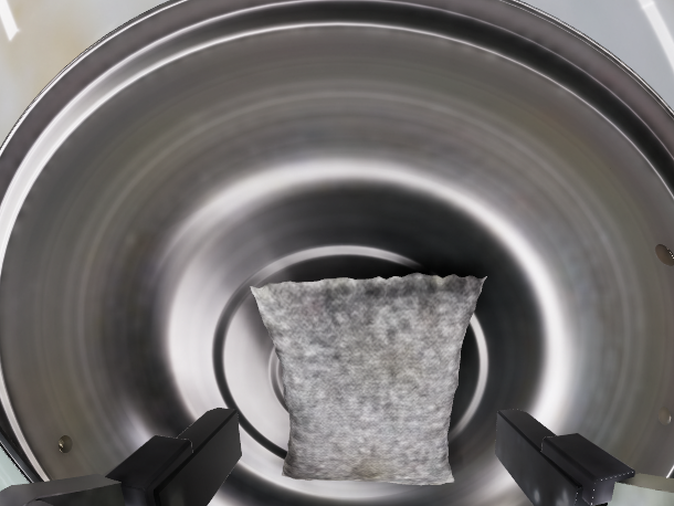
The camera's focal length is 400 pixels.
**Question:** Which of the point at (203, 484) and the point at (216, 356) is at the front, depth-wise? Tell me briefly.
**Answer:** Should be the point at (203, 484).

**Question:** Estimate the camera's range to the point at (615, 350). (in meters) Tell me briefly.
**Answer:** Depth: 0.134 metres.

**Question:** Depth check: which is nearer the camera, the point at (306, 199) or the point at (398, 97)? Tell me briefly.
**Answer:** The nearer one is the point at (398, 97).

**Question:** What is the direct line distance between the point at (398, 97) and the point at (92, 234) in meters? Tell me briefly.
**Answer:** Roughly 0.118 metres in a straight line.

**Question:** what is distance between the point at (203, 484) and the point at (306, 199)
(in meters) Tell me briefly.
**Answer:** I get 0.106 metres.

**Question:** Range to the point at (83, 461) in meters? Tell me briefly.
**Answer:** It's about 0.143 metres away.

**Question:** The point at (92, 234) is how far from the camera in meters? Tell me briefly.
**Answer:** Depth: 0.129 metres.

